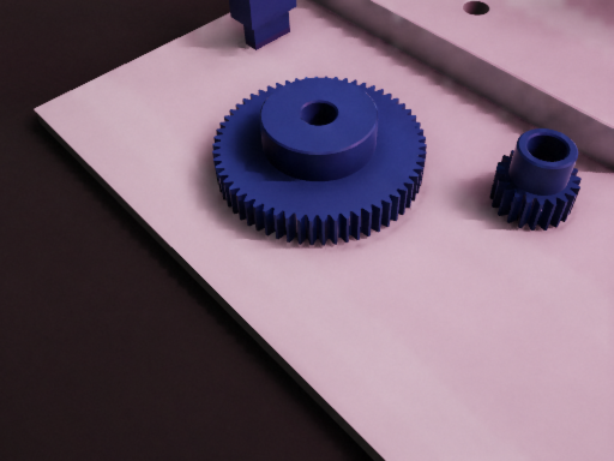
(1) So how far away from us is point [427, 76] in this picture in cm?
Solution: 22.7 centimeters
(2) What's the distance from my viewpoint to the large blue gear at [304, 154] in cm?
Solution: 17.4 centimeters
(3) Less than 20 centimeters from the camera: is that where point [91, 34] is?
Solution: No
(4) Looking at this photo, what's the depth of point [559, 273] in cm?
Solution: 17.1 centimeters
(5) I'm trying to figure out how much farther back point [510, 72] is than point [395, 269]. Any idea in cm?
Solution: 3.1 centimeters
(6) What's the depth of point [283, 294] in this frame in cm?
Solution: 17.0 centimeters
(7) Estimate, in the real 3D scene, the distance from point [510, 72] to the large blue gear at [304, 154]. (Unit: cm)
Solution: 7.7 centimeters
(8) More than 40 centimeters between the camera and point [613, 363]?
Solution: No
